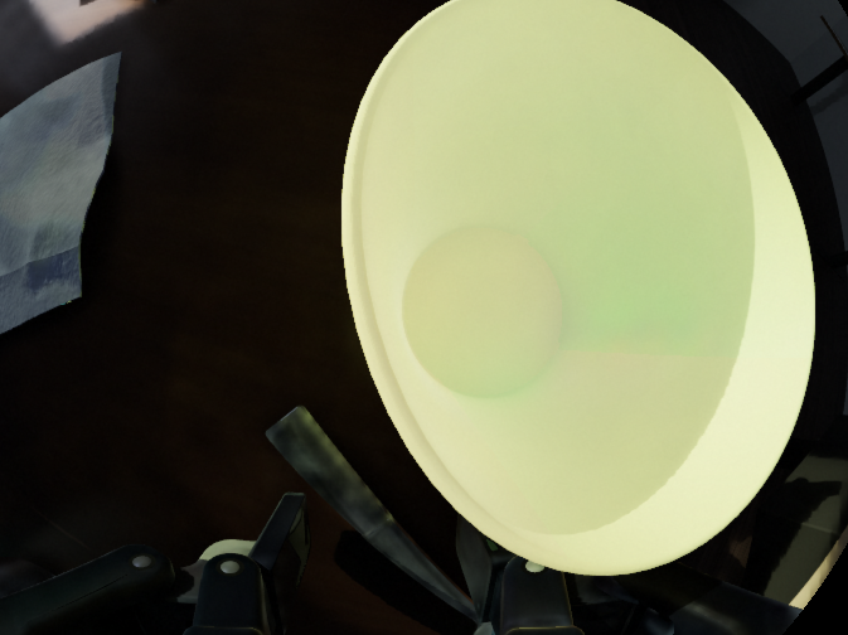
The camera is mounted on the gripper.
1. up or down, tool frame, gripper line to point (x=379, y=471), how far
1.4 cm up
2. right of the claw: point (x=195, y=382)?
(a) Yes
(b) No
(b) No
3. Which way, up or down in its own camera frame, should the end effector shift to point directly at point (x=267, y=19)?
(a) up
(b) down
(a) up
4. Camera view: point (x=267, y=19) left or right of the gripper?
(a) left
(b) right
(a) left
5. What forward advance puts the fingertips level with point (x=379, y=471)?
0.5 cm
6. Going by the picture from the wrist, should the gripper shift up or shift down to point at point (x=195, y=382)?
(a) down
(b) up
(b) up
